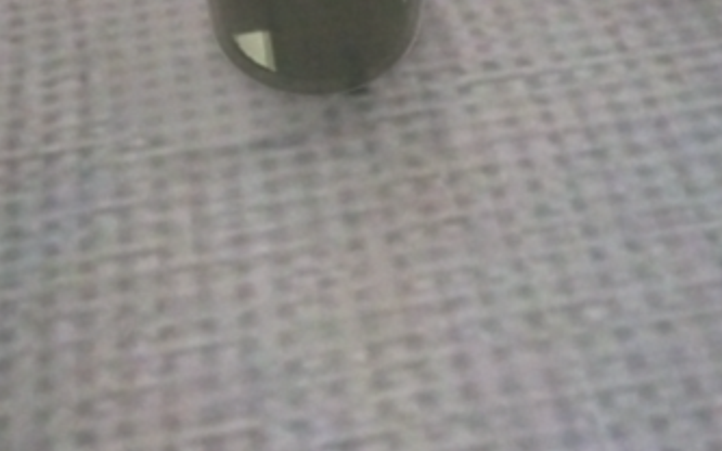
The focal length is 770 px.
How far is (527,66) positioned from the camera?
0.263 m

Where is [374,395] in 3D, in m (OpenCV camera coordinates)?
(0.002, 0.044, 0.216)

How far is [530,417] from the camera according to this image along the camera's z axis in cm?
21.6

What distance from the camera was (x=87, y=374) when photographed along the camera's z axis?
0.700 ft

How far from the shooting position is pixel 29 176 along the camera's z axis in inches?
9.32

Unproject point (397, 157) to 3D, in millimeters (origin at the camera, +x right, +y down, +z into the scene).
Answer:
(11, -23, 246)

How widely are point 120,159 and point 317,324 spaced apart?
0.083 meters

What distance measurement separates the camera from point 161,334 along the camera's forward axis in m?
0.219

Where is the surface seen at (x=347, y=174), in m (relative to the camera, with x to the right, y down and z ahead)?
(-0.005, -0.017, 0.242)

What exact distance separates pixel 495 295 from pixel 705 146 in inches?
3.43

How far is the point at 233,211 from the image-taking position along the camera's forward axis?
9.26 inches

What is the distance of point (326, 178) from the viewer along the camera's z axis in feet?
0.792

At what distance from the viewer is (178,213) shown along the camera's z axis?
234mm

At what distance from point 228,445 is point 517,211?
10.7 cm

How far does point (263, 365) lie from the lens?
217 mm

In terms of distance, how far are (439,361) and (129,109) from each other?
0.127 m
